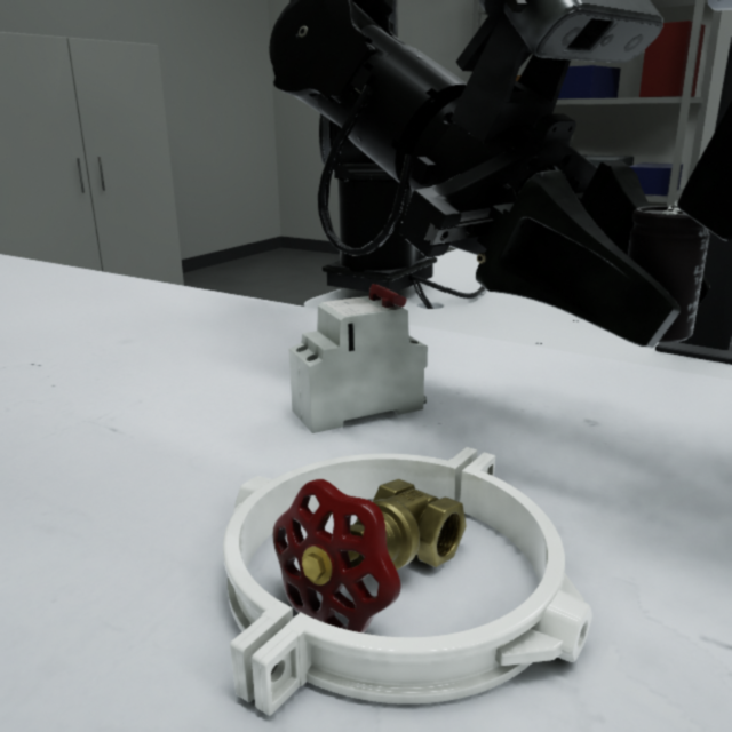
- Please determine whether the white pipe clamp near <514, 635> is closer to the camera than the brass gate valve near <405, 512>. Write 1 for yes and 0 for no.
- 1
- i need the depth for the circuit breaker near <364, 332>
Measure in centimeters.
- 36.4 centimeters
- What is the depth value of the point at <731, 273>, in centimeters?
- 48.9 centimeters
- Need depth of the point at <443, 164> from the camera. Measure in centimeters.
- 30.6 centimeters
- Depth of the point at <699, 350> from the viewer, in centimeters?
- 50.5 centimeters
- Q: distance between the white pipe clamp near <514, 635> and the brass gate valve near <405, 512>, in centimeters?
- 6.0 centimeters
